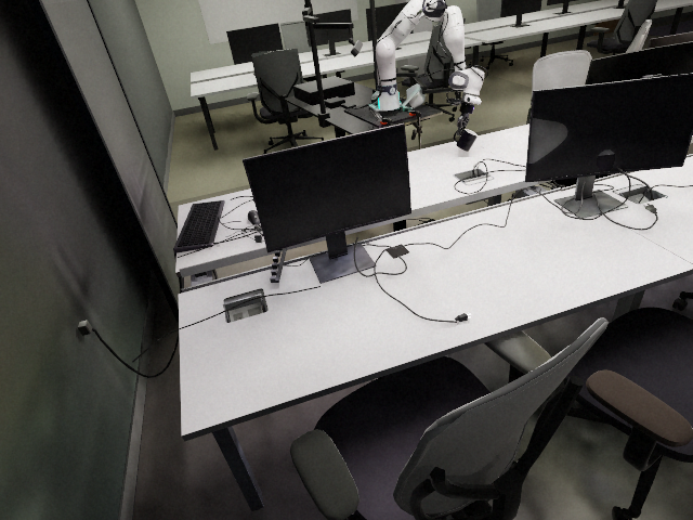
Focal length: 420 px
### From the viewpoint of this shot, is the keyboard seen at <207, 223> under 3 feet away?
no

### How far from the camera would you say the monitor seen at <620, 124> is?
5.3 feet

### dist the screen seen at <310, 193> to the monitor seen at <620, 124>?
4.0 feet

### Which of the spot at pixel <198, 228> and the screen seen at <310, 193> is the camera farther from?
the spot at pixel <198, 228>

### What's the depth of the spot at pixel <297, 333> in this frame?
4.6 feet

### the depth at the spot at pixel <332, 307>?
4.9 feet

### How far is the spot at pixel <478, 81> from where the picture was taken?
7.4 feet

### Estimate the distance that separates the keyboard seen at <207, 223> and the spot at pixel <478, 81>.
5.2 feet

